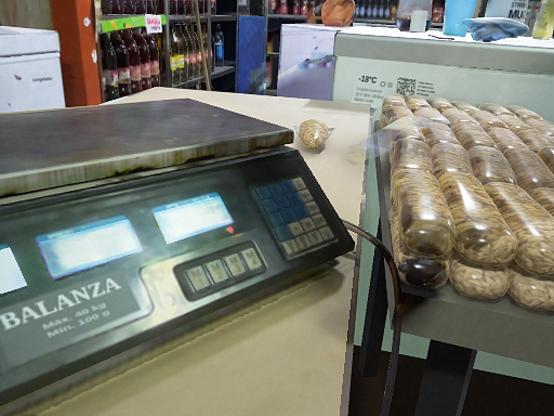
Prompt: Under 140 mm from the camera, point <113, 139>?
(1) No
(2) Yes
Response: 1

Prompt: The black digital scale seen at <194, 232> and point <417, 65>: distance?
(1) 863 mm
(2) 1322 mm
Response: 1

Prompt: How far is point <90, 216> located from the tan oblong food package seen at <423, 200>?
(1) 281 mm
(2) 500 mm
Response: 1

